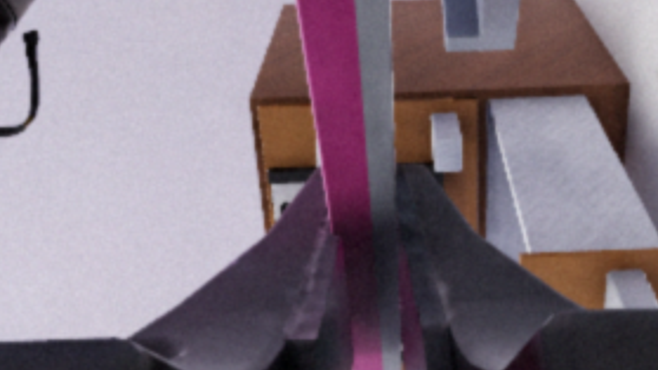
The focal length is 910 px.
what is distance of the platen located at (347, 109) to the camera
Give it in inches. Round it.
3 in
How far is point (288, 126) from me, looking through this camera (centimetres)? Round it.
49 cm
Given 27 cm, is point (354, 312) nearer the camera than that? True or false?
true
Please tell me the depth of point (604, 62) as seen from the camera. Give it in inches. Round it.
20 in
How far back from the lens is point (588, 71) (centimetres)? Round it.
49 cm
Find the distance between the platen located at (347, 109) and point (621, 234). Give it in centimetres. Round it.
29 cm
